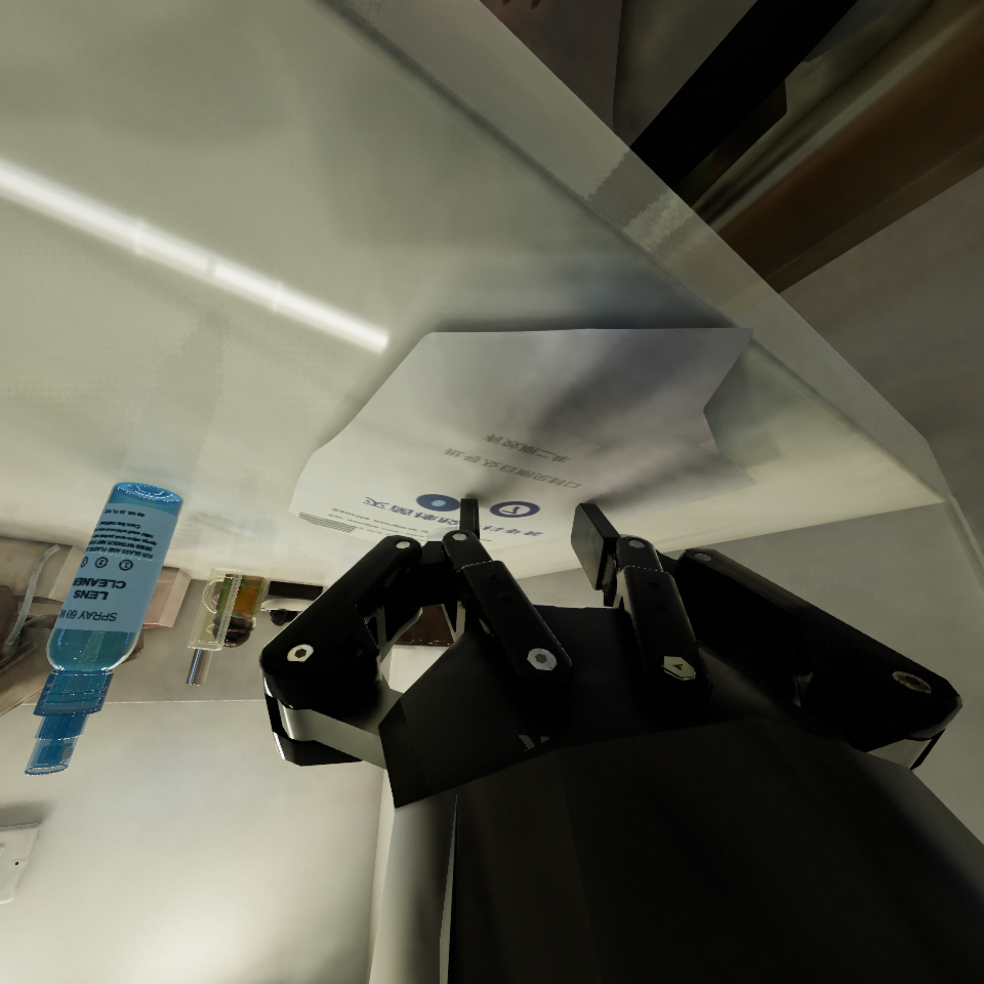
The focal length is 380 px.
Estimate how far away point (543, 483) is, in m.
0.144
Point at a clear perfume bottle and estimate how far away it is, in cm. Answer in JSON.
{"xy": [210, 631], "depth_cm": 40.2}
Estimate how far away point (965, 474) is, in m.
0.175
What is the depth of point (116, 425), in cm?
14.1
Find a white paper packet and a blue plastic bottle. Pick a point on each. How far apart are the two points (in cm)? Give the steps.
White paper packet: at (534, 469), depth ≈ 13.4 cm
Blue plastic bottle: at (105, 602), depth ≈ 17.1 cm
Gap across the image ≈ 19.3 cm
Depth gap = 17.1 - 13.4 = 3.7 cm
Total distance = √(gap across the image² + depth gap²) = √(19.3² + 3.7²) = 19.7 cm
